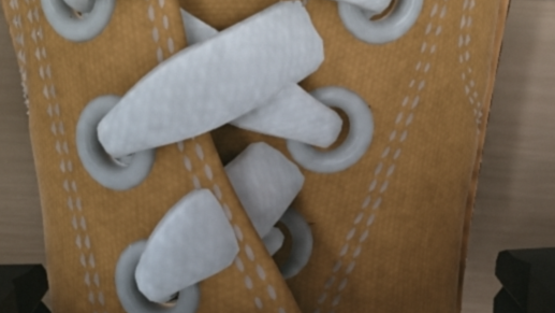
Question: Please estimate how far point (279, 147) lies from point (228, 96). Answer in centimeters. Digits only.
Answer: 1.3

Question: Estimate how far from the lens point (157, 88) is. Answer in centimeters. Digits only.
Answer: 5.5

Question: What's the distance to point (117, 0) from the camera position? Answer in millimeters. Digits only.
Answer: 57

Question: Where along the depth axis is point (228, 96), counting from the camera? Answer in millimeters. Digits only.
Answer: 55

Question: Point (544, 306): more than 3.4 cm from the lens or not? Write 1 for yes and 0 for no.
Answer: 1

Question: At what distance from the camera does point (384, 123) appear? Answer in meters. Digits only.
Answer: 0.067

